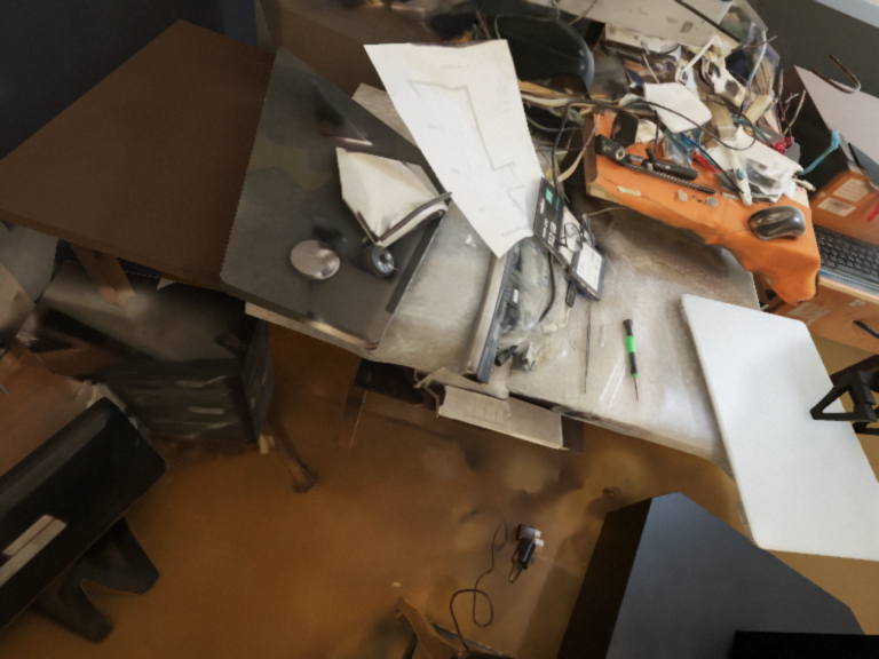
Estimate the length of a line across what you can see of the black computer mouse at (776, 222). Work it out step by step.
Actual span: about 5.4 cm
Edge pixels: (775, 206), (777, 239)
Span in the image = sqrt((777 - 775)^2 + (239 - 206)^2) = 33 px
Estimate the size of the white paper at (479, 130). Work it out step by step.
Actual span: about 30.9 cm
Edge pixels: (434, 42), (533, 235)
Span in the image = sqrt((533 - 434)^2 + (235 - 42)^2) = 217 px
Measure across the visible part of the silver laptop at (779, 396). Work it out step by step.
Actual span: about 37.4 cm
Edge pixels: (754, 310), (825, 555)
Span in the image = sqrt((825 - 754)^2 + (555 - 310)^2) = 255 px
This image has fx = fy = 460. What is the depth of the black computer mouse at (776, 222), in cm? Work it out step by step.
Distance = focal length * actual span / span in the image = 460 * 5.4 / 33 = 75.3 cm
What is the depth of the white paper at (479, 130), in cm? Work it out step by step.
Distance = focal length * actual span / span in the image = 460 * 30.9 / 217 = 65.5 cm
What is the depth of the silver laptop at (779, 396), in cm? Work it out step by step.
Distance = focal length * actual span / span in the image = 460 * 37.4 / 255 = 67.5 cm
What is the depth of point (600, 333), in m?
0.679
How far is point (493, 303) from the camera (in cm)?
58.0
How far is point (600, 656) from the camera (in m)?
0.955
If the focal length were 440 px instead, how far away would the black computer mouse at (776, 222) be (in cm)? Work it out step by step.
Distance = focal length * actual span / span in the image = 440 * 5.4 / 33 = 72.0 cm
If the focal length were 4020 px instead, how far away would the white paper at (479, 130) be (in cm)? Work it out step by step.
Distance = focal length * actual span / span in the image = 4020 * 30.9 / 217 = 572.4 cm
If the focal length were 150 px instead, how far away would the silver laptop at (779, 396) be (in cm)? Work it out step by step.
Distance = focal length * actual span / span in the image = 150 * 37.4 / 255 = 22.0 cm
